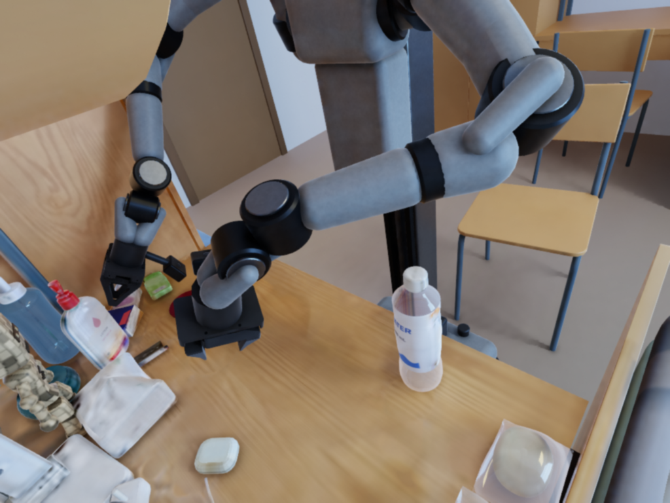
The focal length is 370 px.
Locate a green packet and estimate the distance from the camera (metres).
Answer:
(156, 291), 0.830 metres

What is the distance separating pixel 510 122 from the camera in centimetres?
33.3

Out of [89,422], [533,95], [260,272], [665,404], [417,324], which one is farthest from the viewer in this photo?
[89,422]

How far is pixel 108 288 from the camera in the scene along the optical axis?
27.17 inches

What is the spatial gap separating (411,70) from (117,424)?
789 millimetres

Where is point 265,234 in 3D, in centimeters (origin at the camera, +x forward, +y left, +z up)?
(36.8, 6.9, 1.7)

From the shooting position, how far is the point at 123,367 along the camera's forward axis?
1.992ft

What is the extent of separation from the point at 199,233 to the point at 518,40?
5.206ft

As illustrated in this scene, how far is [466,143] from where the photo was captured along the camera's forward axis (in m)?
0.344

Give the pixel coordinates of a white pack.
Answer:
[120,416]

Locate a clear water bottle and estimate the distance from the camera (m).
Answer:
(424, 362), 0.492 m

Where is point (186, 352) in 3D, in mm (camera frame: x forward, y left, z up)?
(454, 182, -123)

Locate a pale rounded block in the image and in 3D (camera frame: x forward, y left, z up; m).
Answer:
[212, 454], at (0.502, 0.166, -0.275)

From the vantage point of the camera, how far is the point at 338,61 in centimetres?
64.1

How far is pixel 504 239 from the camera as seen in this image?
1238mm

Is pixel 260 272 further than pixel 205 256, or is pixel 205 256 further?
pixel 205 256

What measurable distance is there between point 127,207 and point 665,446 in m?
0.856

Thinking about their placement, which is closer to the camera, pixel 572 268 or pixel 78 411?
pixel 78 411

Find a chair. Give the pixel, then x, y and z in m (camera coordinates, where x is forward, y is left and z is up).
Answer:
[510,212], at (1.349, -0.640, 0.142)

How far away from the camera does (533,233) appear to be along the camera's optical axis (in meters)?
1.235

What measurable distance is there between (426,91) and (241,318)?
2.050 feet

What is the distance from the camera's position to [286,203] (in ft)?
1.194

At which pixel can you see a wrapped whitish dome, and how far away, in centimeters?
(513, 452), 41.4 centimeters
